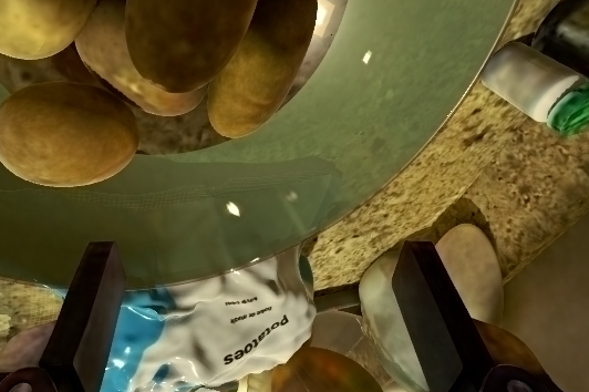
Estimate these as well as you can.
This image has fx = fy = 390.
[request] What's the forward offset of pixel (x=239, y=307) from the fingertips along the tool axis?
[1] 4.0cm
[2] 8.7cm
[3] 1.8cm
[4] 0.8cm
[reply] [2] 8.7cm
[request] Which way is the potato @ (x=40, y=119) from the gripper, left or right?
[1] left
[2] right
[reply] [1] left
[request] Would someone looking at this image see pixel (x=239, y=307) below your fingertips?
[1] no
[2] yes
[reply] [2] yes
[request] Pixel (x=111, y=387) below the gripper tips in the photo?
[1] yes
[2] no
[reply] [1] yes
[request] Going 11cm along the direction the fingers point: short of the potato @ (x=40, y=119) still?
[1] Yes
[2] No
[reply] [2] No
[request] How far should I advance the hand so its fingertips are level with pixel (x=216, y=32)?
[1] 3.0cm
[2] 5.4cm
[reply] [2] 5.4cm
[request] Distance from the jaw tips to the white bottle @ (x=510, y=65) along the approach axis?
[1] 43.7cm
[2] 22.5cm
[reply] [2] 22.5cm
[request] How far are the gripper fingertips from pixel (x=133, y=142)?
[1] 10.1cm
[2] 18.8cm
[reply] [1] 10.1cm
